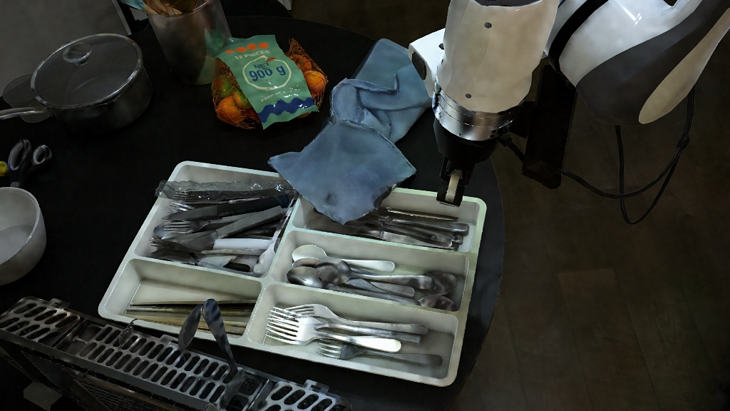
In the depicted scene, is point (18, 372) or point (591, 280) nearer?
point (18, 372)

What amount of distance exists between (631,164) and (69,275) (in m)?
1.574

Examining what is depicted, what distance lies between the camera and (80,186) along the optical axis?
1.103m

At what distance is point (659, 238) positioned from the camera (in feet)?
5.752

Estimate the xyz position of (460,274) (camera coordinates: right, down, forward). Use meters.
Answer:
(0.135, 0.097, 0.909)

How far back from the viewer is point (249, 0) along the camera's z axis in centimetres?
184.9

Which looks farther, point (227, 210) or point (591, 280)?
point (591, 280)

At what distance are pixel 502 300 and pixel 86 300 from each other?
1.075 metres

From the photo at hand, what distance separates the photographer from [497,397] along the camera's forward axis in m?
1.537

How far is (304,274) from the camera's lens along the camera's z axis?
3.037 ft

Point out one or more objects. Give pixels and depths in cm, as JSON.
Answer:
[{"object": "wrapped fork", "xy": [168, 190], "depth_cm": 101.2}, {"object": "spoon", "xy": [332, 272], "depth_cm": 91.2}, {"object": "clear glass saucepan lid", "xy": [105, 61], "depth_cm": 113.6}, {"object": "grey dishwasher cutlery basket", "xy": [104, 373], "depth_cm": 60.9}, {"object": "knife", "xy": [431, 224], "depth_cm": 95.6}, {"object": "blue towel", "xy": [363, 175], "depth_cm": 97.3}]

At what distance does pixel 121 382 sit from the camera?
625mm

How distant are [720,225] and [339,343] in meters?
1.351

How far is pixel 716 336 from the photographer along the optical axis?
5.148 feet

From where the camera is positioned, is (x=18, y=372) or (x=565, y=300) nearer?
(x=18, y=372)

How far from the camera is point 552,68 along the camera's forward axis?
0.666m

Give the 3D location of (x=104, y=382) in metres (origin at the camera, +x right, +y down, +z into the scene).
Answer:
(-0.285, 0.193, 0.702)

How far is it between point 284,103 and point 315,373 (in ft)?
1.550
